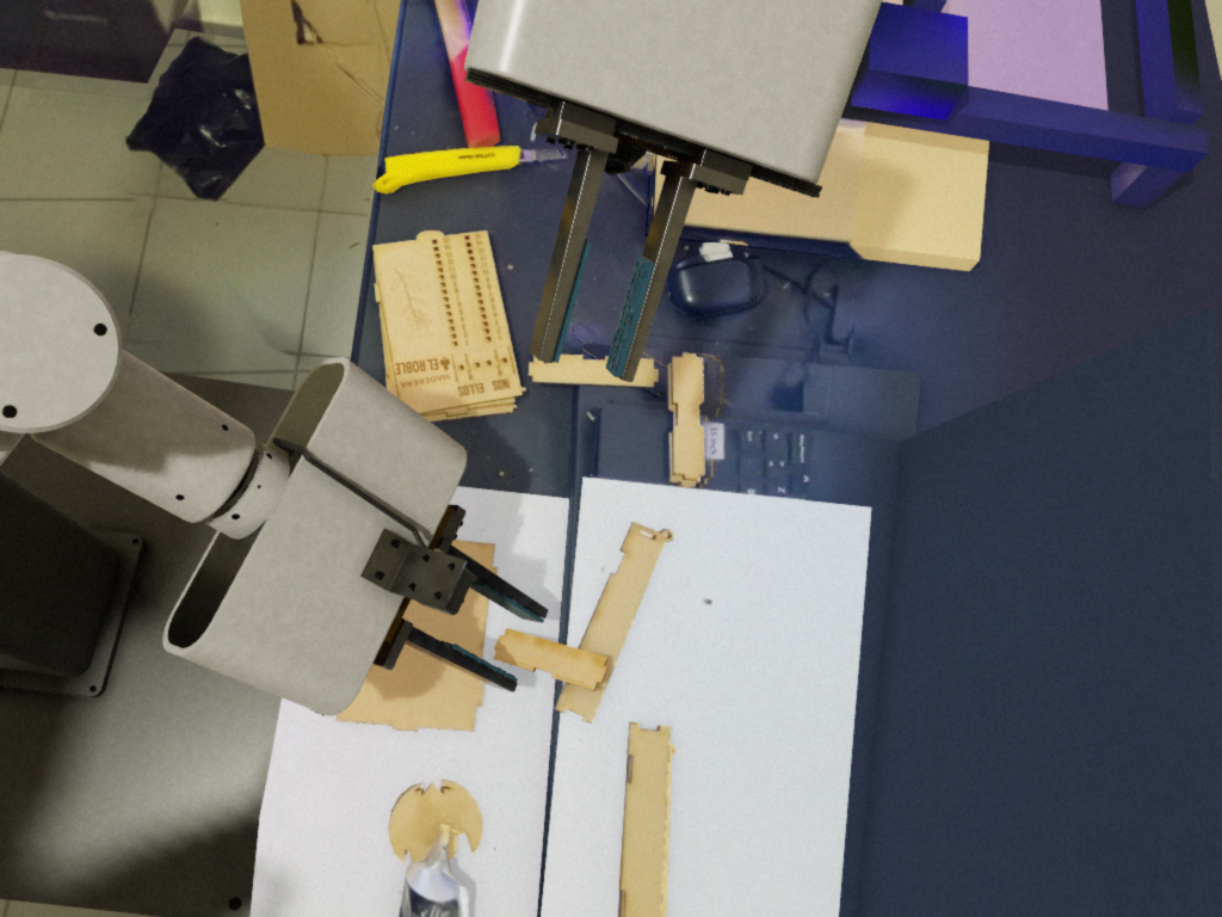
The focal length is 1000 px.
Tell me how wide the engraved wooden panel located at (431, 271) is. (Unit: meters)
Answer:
0.083 metres, roughly.
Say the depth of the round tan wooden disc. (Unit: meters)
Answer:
I'd say 0.593 metres.
